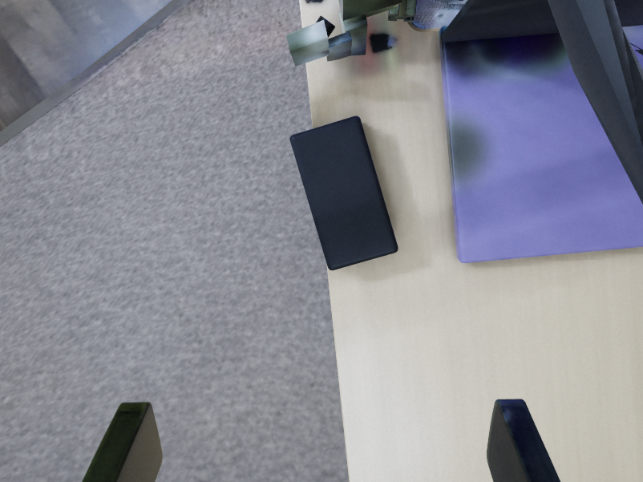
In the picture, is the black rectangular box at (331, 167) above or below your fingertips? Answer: Above
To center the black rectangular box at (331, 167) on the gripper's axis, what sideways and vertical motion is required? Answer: Right: 0.4cm; down: 6.9cm
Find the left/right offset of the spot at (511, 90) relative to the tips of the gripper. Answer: Right: 19.0cm
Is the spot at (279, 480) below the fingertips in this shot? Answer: Yes
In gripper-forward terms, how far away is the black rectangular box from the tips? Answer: 35.3cm
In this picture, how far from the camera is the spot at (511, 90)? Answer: 50.3cm
